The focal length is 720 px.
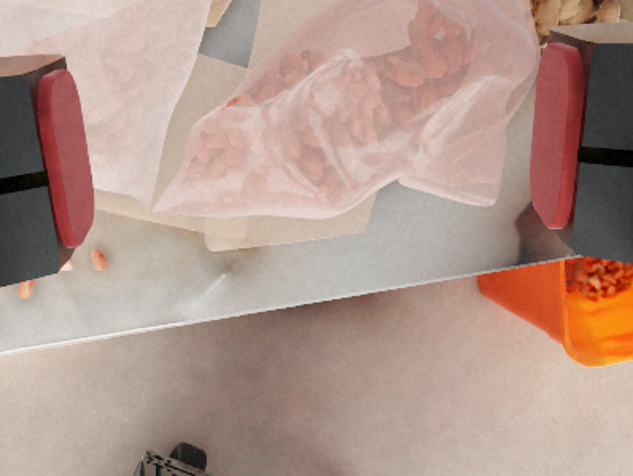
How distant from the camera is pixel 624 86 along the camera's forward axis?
12.6 cm

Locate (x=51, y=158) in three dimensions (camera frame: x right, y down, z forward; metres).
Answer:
(-0.050, -0.015, 0.134)

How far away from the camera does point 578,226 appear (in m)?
0.137

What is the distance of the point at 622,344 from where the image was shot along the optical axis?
1.027m

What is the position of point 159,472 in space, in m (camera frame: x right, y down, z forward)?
(-0.209, 0.313, 0.934)

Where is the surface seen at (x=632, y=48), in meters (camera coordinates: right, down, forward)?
(0.051, -0.031, 0.124)

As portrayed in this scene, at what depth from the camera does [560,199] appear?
0.453 feet

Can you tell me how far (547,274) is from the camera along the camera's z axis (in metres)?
1.006

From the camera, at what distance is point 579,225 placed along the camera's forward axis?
0.448 feet

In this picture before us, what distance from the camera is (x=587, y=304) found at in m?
1.221

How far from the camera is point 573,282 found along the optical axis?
1252 millimetres

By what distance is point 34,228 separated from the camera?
134mm
